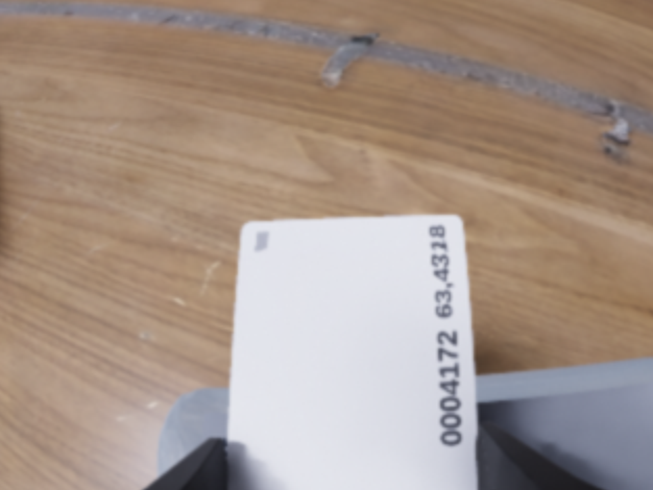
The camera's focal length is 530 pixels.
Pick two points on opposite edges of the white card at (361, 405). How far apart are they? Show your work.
True size ≈ 5.4 cm
Edges: (230, 405), (475, 405)
Size in the image = 475 − 230 = 245 px
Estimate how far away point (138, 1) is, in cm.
37.2
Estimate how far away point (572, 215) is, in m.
0.26
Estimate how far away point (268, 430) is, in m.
0.11
